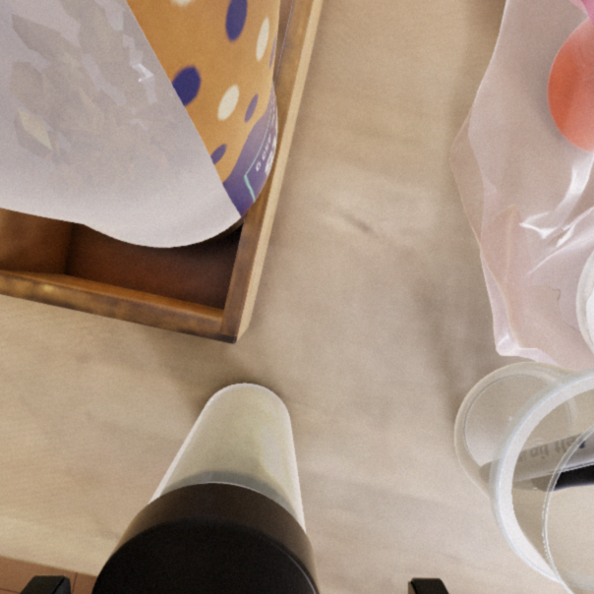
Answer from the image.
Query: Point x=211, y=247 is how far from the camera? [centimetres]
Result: 15.6 centimetres
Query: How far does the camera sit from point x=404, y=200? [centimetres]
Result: 17.0 centimetres
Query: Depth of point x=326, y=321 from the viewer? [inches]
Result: 6.7 inches
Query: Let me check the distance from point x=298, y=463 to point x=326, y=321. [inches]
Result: 3.3 inches
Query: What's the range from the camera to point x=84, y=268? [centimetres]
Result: 15.2 centimetres
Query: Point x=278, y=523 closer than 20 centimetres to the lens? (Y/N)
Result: Y
